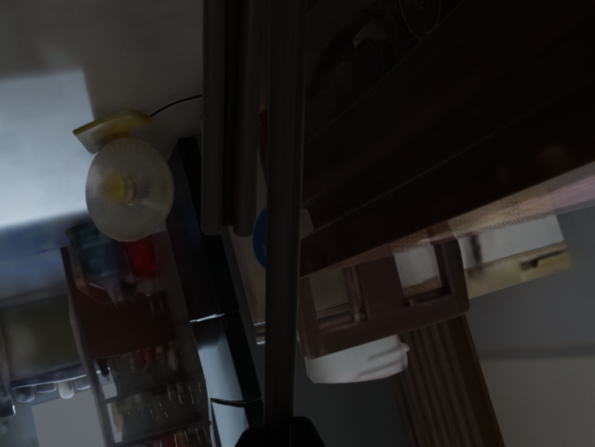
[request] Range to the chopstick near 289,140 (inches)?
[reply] 4.1 in
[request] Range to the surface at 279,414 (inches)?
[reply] 4.4 in
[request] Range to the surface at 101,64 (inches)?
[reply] 75.3 in
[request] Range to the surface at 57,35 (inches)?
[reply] 66.2 in
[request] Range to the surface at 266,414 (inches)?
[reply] 4.4 in
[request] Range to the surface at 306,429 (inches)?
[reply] 4.1 in
